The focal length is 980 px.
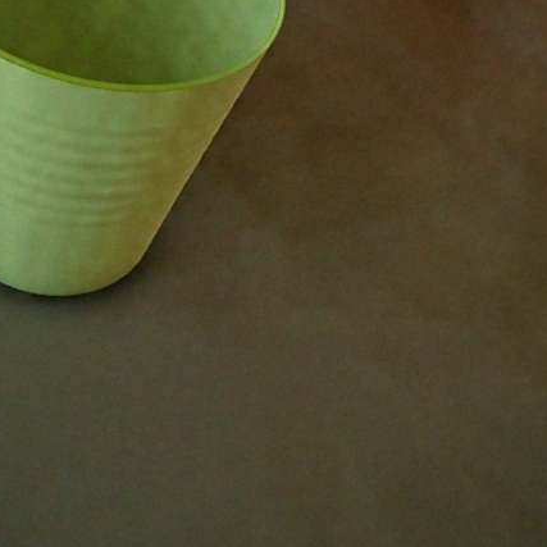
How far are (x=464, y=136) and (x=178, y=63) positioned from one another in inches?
4.74

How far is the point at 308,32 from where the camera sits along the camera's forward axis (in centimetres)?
33.4

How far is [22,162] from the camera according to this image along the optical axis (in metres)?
0.19

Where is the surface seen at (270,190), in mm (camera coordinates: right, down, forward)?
(-1, -24, 284)

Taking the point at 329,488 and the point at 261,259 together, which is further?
the point at 261,259

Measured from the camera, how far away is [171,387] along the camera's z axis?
9.28 inches

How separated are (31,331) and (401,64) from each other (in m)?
0.17

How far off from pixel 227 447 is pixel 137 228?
0.06 m

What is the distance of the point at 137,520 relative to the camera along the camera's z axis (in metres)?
0.21

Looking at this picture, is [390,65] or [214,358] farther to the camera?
[390,65]

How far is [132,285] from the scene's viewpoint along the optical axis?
25.0 cm

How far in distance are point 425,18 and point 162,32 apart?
15.0 centimetres

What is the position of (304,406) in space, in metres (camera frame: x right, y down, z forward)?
(0.008, 0.033, 0.244)

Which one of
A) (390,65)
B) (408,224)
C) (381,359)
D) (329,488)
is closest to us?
(329,488)

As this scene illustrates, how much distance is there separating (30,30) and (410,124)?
13.3cm

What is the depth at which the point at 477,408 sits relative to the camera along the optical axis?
259 millimetres

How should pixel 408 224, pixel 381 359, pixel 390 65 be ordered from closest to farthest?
pixel 381 359 → pixel 408 224 → pixel 390 65

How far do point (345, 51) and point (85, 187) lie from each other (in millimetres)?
160

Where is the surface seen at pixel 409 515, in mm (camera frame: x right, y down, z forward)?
(32, 57, 235)

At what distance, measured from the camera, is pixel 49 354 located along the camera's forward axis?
23.1cm

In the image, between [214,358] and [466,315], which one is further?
[466,315]

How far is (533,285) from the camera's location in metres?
0.29

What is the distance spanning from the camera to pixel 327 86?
1.049 ft
